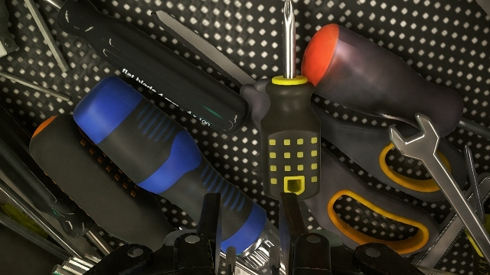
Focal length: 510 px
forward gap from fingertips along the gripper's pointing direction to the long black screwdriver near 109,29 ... 5cm.
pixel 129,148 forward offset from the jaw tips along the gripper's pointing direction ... 3cm.
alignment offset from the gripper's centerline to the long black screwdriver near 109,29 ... Left: 7cm / up: 7cm.
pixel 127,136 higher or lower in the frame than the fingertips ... Higher.
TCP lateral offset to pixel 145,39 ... Left: 5cm.
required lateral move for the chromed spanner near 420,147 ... Right.
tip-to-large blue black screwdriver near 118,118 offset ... Left: 6cm / up: 3cm / forward: 3cm.
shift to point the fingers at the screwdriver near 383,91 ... Right: 6cm / up: 4cm.
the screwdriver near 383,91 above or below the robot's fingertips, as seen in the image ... Above.
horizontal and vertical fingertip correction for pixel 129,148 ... Left: 6cm / up: 2cm.
